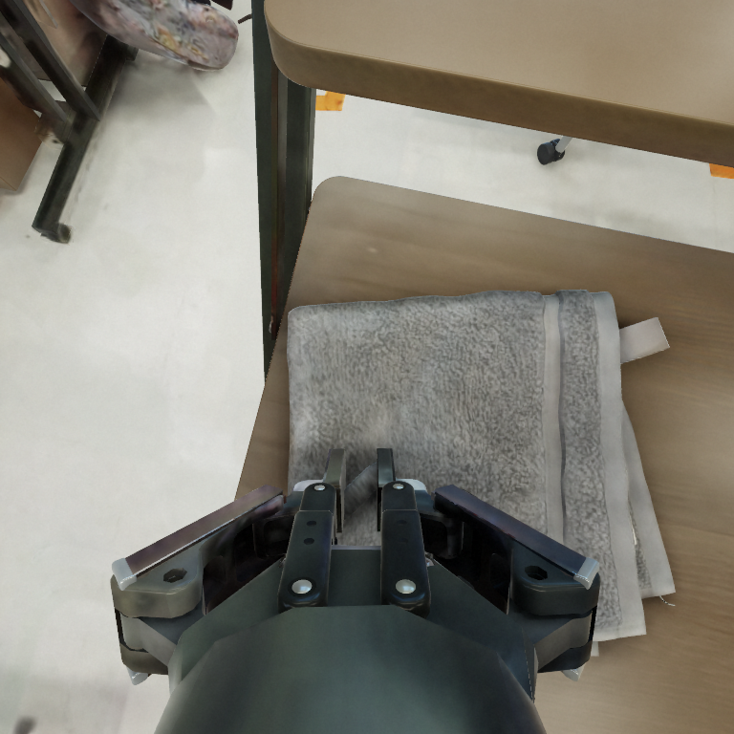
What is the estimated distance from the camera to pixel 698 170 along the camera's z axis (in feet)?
3.669

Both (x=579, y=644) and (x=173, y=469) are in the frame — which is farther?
(x=173, y=469)

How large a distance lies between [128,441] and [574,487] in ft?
3.056

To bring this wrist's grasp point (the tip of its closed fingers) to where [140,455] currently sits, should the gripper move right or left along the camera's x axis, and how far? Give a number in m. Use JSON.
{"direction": "left", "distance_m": 0.465}

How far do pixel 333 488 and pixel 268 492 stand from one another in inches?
0.92

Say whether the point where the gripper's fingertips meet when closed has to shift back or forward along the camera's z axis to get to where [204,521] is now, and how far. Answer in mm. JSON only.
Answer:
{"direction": "back", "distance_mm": 70}

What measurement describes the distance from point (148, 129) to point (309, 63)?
1.207m

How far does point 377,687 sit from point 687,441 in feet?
0.811

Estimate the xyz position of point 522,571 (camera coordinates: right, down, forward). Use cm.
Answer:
(4.1, 5.4, 11.8)

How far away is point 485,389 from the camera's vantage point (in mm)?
219

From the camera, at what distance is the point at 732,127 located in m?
0.133

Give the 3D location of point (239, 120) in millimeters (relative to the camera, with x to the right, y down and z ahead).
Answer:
(-324, -624, 1120)

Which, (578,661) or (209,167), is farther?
(209,167)

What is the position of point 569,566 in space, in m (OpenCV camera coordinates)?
(0.054, 0.053, 0.118)

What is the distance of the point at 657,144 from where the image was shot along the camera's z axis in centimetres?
14.4

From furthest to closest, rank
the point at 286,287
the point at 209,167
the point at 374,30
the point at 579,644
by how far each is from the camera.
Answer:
the point at 209,167 → the point at 286,287 → the point at 374,30 → the point at 579,644

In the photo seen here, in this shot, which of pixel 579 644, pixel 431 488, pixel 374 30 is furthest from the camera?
pixel 431 488

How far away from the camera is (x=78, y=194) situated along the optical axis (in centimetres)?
105.8

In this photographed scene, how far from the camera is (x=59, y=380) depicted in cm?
94.8

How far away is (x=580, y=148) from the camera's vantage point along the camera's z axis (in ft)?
3.692

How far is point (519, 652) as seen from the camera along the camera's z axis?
97 millimetres

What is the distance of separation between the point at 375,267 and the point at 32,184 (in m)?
1.199

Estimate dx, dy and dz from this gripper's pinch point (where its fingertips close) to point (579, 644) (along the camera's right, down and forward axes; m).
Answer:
(0.059, 0.024, -0.093)

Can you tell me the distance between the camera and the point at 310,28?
5.47 inches

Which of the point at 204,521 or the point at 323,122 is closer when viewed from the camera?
the point at 204,521

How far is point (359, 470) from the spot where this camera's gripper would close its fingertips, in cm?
0.1

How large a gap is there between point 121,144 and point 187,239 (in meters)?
0.318
